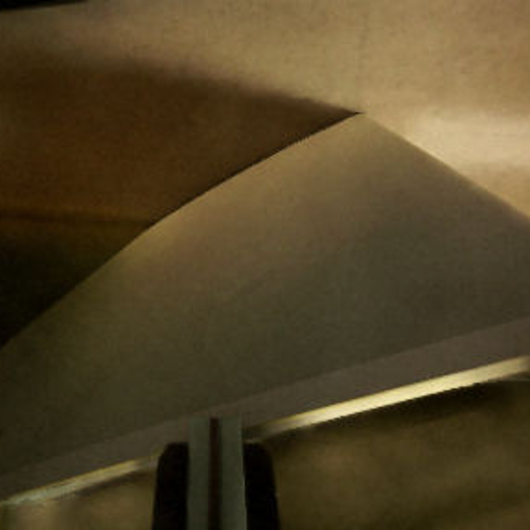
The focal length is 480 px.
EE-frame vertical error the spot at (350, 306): up: 0.8 centimetres
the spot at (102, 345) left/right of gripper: left
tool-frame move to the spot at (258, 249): right: 2.8 centimetres / down: 3.4 centimetres / forward: 16.6 centimetres
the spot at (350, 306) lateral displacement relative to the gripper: right: 4.4 centimetres
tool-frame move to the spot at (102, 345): left: 5.9 centimetres / down: 7.0 centimetres / forward: 12.2 centimetres
